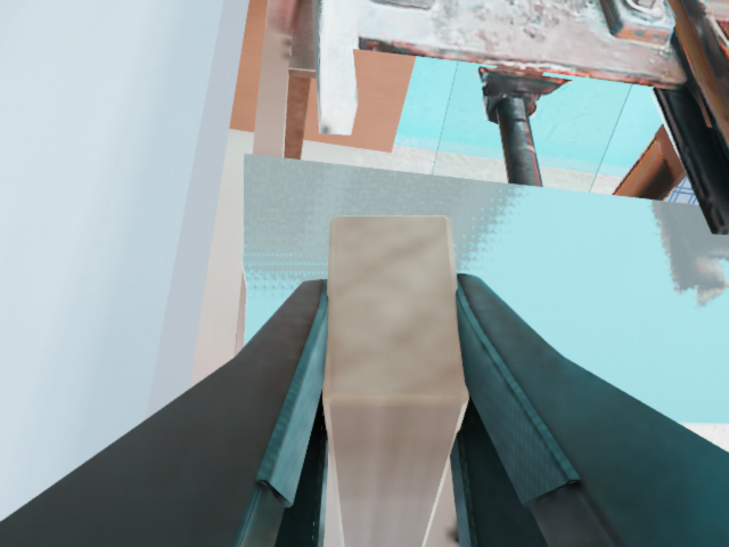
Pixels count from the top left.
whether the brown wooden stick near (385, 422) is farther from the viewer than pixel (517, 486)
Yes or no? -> yes
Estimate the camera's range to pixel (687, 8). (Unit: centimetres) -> 55.8 cm.
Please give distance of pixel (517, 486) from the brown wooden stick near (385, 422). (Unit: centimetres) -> roughly 3.1 cm
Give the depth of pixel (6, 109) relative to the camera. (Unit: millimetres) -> Pixel (6, 109) sits about 220 mm away.
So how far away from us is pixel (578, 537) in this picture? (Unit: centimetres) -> Roughly 5.0 cm from the viewpoint.
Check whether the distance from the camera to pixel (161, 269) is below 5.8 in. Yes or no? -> no
